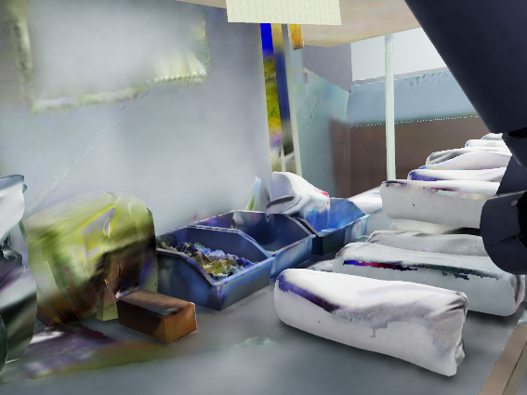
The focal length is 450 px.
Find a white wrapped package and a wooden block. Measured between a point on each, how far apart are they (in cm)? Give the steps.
White wrapped package: at (379, 323), depth: about 43.3 cm
Wooden block: at (150, 310), depth: about 52.7 cm
Gap across the image: about 23.5 cm
Depth gap = 52.7 - 43.3 = 9.4 cm
Total distance = sqrt(gap across the image^2 + depth gap^2) = sqrt(23.5^2 + 9.4^2) = 25.3 cm
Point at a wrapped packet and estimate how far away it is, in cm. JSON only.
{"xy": [443, 244], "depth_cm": 56.8}
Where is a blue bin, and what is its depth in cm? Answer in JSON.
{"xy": [296, 248], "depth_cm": 72.8}
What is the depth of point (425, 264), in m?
0.522
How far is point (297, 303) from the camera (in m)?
0.503
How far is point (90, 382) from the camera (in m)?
0.449
